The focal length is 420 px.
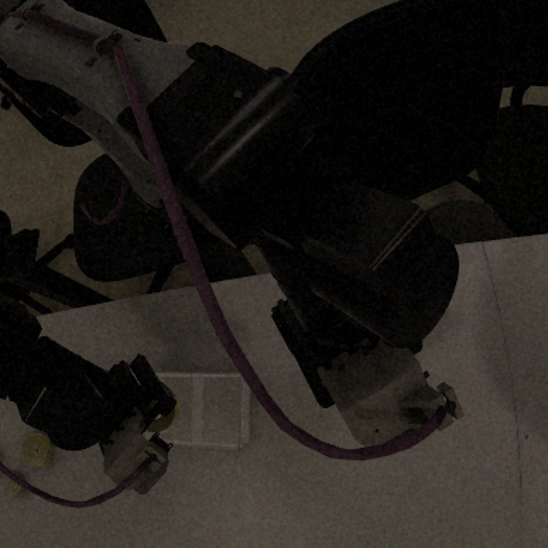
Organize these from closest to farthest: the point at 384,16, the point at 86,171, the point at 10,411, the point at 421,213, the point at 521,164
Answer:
the point at 421,213
the point at 384,16
the point at 10,411
the point at 521,164
the point at 86,171

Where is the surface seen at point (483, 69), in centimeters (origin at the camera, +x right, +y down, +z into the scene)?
(37.9, -36.7, 63.2)

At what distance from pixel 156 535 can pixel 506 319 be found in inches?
24.15

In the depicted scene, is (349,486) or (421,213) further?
(349,486)

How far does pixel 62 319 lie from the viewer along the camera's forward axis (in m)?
0.677

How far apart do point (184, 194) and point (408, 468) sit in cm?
49.0

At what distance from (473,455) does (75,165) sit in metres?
1.945

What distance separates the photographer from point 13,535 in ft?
1.825

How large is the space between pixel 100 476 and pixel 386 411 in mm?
534

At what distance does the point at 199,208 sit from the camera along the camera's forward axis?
0.197 m

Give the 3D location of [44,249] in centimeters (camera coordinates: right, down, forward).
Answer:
(-101.9, -13.3, 168.6)

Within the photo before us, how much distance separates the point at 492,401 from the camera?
51.8cm

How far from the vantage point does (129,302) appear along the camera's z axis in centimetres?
66.2

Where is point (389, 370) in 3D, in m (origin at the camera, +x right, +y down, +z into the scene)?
(0.072, 0.058, 0.250)

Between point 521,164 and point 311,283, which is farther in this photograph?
point 521,164

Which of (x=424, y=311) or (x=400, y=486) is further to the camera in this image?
(x=400, y=486)

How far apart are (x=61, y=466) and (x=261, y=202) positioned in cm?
61.9

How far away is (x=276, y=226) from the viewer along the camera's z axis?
206mm

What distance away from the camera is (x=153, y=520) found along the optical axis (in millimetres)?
538

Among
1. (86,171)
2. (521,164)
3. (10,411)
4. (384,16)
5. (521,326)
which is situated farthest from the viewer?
(86,171)

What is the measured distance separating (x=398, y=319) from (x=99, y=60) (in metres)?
0.210

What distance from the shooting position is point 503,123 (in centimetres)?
99.7

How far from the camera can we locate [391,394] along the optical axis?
9.44 inches
